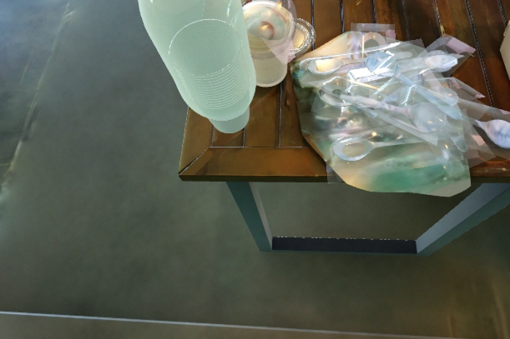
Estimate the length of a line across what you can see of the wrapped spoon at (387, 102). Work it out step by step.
Actual size ~ 4.9 cm
Edges: (385, 115), (393, 82)
Size in the image = sqrt((393 - 385)**2 + (115 - 82)**2) = 34 px
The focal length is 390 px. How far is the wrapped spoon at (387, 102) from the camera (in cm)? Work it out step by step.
Depth = focal length * actual size / size in the image = 390 * 4.9 / 34 = 56.2 cm
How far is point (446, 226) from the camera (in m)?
0.917
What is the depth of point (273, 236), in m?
1.206
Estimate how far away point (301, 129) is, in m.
0.561
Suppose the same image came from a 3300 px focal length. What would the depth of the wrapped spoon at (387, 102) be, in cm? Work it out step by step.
Depth = focal length * actual size / size in the image = 3300 * 4.9 / 34 = 475.6 cm
